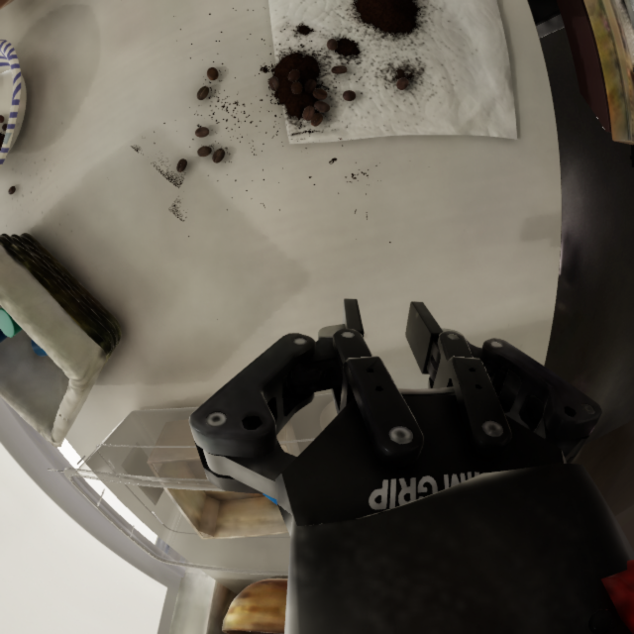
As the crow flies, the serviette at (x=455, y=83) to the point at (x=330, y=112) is 9.7 cm.
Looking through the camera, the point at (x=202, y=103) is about 18.3 cm away.
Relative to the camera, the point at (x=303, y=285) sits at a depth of 24.7 cm.
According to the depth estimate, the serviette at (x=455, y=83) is 17.2 cm from the camera.
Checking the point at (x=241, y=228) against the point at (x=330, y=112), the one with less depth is the point at (x=330, y=112).
